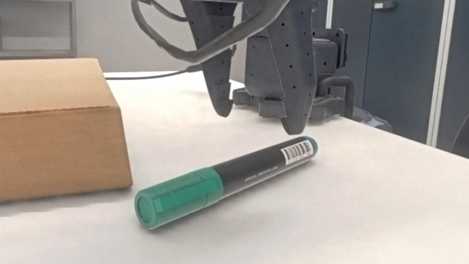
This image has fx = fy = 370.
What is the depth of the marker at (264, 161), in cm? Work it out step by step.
Physical size ≈ 1.6 cm
Edges: (260, 149), (270, 177)
Size in the image = √((270 - 260)² + (177 - 149)²) = 30 px
Distance = focal length × physical size / size in the image = 370 × 1.6 / 30 = 19.7 cm
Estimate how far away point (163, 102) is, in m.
0.411
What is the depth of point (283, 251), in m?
0.147
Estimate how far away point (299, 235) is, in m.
0.159
